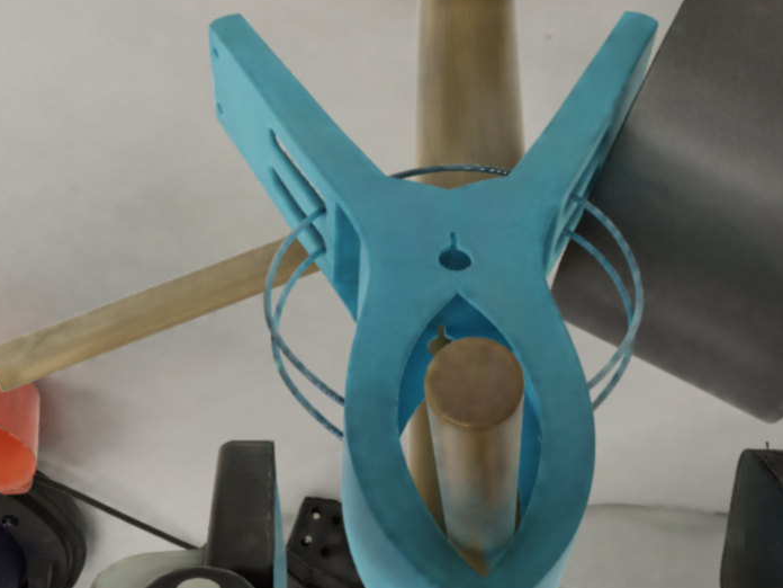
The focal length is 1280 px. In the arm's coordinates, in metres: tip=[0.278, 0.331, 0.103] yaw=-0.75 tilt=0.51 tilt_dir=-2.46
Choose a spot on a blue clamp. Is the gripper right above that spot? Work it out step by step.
Blue clamp: pixel (414, 270)
Spot straight below the gripper: (483, 274)
Error right in the picture: about -0.011 m
Error up in the picture: about 0.007 m
Picture right, in the arm's axes = (cos(yaw), sin(yaw)) = (cos(-0.75), sin(-0.75)) = (0.732, -0.682)
Picture up, in the arm's axes = (-sin(yaw), cos(yaw)) = (0.682, 0.732)
Move = error right * picture right + error up * picture up = -0.011 * (0.732, -0.682) + 0.007 * (0.682, 0.732) = (-0.003, 0.013) m
Goal = tip + move = (0.278, 0.331) + (-0.003, 0.013) = (0.275, 0.344) m
Distance to move = sqrt((-0.003)^2 + 0.013^2) = 0.013 m
Lined up (within 0.02 m)? 0.013 < 0.02, so yes
